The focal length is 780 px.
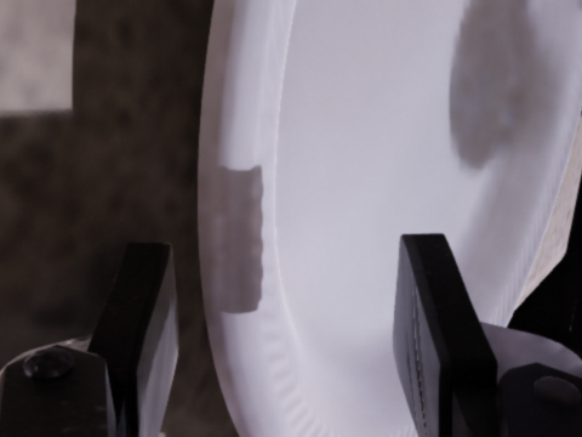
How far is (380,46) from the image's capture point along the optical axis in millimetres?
183

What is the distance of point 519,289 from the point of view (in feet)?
0.923

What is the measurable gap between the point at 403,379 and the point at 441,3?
0.119 m

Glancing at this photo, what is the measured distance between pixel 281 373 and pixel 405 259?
0.131 feet

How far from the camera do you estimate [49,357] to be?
8.3 centimetres

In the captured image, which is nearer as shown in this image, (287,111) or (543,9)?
(287,111)

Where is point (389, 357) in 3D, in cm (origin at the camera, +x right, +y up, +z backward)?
(2.9, -4.0, -22.7)

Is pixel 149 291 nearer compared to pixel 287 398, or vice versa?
pixel 149 291

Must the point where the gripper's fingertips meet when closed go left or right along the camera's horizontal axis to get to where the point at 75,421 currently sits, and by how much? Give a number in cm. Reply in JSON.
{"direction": "left", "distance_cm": 2.0}

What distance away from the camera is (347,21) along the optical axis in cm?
16.7

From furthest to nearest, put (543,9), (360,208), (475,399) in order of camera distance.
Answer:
(543,9) > (360,208) > (475,399)

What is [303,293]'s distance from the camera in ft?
0.592

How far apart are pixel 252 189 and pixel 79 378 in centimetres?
4.6

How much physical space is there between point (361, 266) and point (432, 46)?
61 mm

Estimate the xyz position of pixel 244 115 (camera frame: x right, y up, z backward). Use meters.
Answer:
(-0.007, 0.015, -0.114)

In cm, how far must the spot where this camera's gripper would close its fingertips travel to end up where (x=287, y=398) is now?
3.0

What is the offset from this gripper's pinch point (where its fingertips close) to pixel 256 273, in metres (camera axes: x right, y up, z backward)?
(-0.005, 0.003, 0.002)

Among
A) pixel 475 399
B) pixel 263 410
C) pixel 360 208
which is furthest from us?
pixel 360 208

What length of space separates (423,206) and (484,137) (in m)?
0.046

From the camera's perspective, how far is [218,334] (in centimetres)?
12.7

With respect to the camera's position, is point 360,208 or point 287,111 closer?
point 287,111

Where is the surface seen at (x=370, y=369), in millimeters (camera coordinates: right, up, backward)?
(22, -41, -216)

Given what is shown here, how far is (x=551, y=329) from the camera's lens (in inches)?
19.18

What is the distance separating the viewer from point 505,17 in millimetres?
250

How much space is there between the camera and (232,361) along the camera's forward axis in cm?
13.1

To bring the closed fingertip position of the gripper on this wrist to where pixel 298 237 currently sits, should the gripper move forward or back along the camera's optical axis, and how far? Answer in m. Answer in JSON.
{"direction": "forward", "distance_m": 0.041}

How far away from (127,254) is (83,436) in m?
0.048
